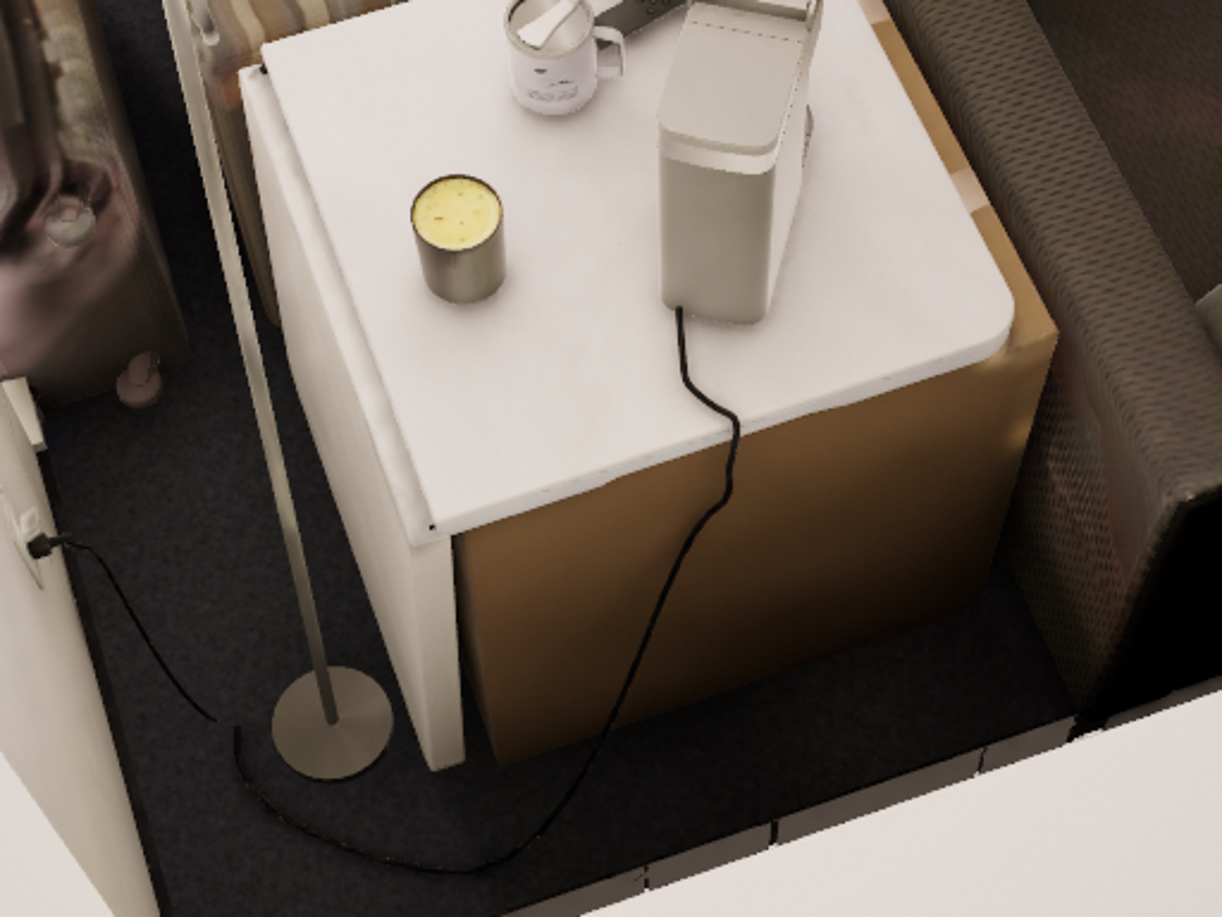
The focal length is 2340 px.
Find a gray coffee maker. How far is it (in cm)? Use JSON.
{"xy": [712, 247], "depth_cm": 215.7}
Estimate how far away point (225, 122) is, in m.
2.608
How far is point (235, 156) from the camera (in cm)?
266.3
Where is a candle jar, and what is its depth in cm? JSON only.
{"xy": [452, 256], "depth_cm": 220.4}
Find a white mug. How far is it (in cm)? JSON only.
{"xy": [552, 91], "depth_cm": 235.4}
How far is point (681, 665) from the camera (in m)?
2.693
